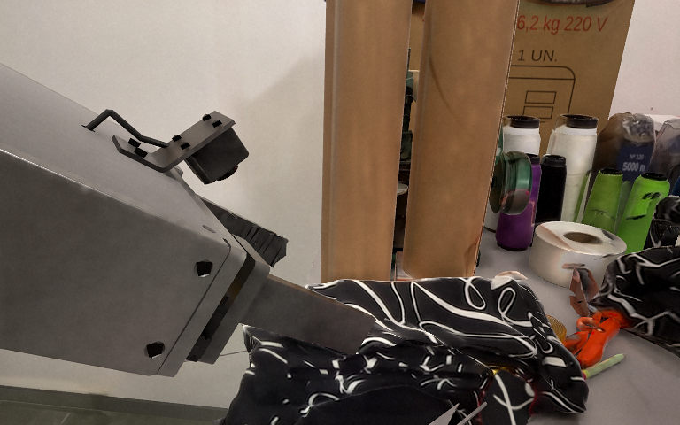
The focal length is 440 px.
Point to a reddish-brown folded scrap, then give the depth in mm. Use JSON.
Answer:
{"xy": [578, 282], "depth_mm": 490}

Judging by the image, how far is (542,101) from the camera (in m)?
0.678

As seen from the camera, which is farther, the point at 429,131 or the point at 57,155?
the point at 429,131

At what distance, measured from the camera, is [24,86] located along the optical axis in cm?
18.4

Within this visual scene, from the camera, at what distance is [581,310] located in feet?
1.576

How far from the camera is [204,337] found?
13.3 cm

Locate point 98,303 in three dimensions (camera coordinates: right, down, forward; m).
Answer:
(-0.061, 0.023, 0.111)

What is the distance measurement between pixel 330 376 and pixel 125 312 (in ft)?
0.748

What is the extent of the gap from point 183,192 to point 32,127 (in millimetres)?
52

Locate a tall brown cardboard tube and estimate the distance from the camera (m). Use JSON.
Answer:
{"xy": [351, 97], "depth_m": 0.354}

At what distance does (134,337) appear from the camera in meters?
0.118

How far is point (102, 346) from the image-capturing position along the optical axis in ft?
0.376

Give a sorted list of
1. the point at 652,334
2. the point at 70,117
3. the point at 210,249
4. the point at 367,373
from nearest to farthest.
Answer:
the point at 210,249, the point at 70,117, the point at 367,373, the point at 652,334

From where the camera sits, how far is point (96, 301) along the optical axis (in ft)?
0.361

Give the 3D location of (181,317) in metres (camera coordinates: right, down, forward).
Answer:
(-0.045, 0.030, 0.124)

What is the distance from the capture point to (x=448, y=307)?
381 mm

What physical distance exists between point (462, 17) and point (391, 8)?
0.058 metres

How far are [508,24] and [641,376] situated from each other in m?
0.323

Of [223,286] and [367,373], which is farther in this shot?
[367,373]
